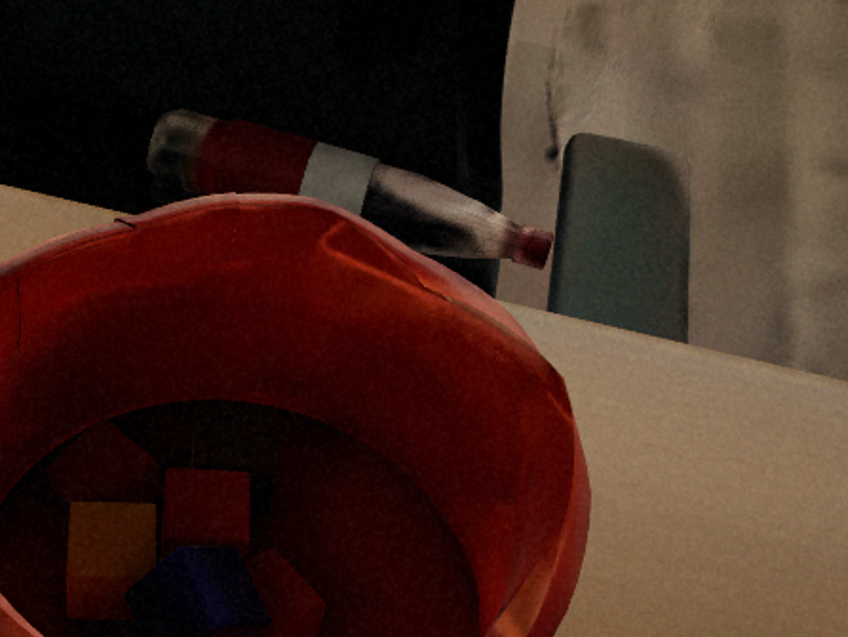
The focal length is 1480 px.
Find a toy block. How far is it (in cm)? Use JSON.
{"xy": [162, 601], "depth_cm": 44.5}
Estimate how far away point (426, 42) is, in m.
1.114
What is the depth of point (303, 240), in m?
0.461
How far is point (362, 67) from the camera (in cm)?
113.6
